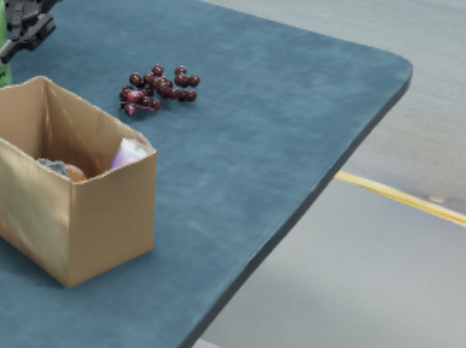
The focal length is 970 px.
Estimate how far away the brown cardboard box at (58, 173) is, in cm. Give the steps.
True size ≈ 20.8 cm
Edge pixels: (7, 241), (106, 113)
Size in the image = √((106 − 7)² + (241 − 113)²) = 162 px
Distance = focal length × true size ÷ size in the image = 970 × 20.8 ÷ 162 = 124.5 cm
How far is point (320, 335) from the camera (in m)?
2.19
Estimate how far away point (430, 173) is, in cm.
275.3
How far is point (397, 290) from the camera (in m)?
2.33
